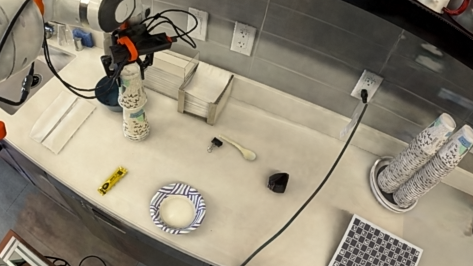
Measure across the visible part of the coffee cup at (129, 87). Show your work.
True size ≈ 7.0 cm
Edges: (119, 90), (143, 84)
Apparent size = √((143 − 119)² + (90 − 84)²) = 25 px
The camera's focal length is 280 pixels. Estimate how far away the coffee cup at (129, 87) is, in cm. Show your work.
Distance from the camera = focal length × true size ÷ apparent size = 280 × 7.0 ÷ 25 = 78.4 cm
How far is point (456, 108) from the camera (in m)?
0.684
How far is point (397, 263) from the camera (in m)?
0.620
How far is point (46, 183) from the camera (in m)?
1.117
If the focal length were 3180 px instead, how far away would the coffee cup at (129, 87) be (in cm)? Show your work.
Distance from the camera = focal length × true size ÷ apparent size = 3180 × 7.0 ÷ 25 = 890.4 cm
